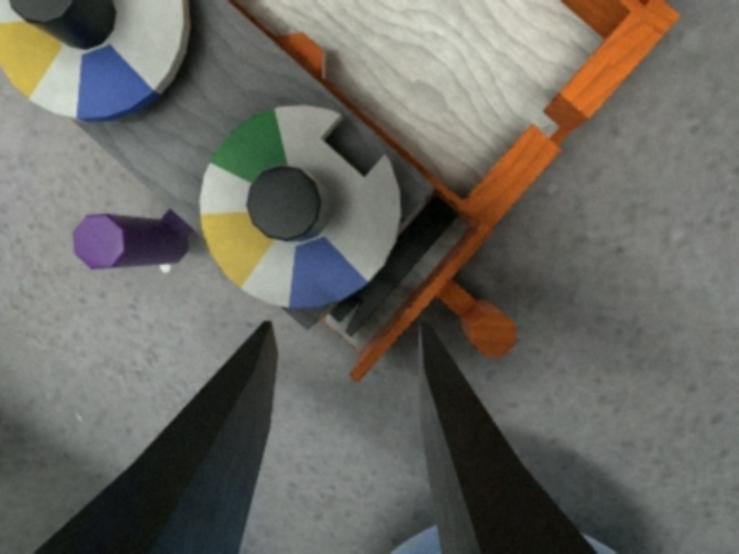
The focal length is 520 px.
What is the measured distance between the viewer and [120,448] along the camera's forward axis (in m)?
0.210

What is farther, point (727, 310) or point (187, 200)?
point (727, 310)

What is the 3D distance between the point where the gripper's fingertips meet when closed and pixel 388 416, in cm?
9.8

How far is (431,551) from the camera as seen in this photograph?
0.152 m

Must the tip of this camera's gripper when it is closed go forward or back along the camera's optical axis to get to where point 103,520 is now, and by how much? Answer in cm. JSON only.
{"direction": "back", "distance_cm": 4.2}

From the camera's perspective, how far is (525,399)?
194mm

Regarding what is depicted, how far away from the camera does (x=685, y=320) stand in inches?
7.37

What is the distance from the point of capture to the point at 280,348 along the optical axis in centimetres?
20.2

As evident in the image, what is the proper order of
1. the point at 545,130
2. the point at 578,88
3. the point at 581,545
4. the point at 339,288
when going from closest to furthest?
the point at 581,545 < the point at 339,288 < the point at 578,88 < the point at 545,130

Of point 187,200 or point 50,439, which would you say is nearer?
point 187,200

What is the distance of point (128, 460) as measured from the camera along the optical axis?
0.210m

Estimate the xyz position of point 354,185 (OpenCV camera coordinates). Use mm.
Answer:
(-4, -23, 133)

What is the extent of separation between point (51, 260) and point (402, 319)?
145 millimetres

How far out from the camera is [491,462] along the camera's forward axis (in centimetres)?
7.4

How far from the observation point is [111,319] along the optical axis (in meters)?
0.207

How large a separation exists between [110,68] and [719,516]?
0.822 ft

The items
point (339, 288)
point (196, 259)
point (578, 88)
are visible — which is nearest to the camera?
point (339, 288)

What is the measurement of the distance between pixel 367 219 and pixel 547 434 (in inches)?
4.64

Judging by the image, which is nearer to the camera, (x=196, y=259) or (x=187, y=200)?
(x=187, y=200)

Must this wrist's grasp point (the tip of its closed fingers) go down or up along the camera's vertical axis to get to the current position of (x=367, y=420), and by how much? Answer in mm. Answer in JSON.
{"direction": "down", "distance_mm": 41}

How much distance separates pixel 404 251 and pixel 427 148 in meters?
0.038

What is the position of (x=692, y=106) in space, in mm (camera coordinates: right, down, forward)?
(116, -61, 183)

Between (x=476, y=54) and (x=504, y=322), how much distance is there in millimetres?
95

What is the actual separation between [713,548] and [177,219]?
0.753ft

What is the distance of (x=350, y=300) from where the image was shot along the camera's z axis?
183 millimetres

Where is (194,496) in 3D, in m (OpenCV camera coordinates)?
(-0.025, 0.031, 0.075)

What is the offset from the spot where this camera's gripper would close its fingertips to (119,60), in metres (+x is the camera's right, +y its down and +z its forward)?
(-0.060, -0.070, 0.027)
